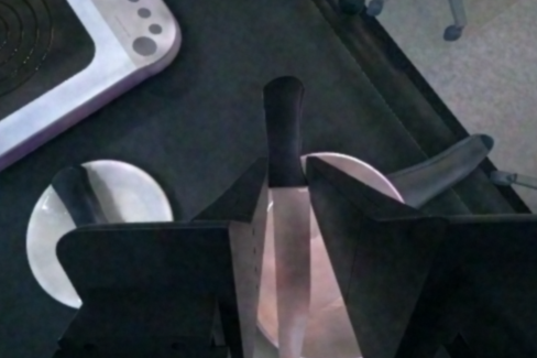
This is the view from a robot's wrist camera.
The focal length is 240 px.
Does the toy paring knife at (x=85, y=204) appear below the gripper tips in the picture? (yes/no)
Yes
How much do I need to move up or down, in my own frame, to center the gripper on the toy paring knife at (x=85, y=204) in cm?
Down: 4.4 centimeters
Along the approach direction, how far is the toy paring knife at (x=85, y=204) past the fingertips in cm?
Around 2.7 centimeters
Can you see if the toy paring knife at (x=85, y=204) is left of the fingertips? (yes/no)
Yes
